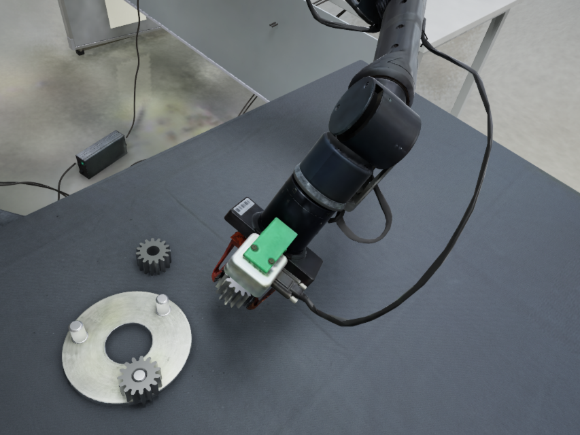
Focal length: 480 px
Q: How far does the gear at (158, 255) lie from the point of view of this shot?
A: 61.6 centimeters
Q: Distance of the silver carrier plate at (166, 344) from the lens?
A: 55.6 centimeters
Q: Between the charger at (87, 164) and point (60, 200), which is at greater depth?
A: the charger at (87, 164)
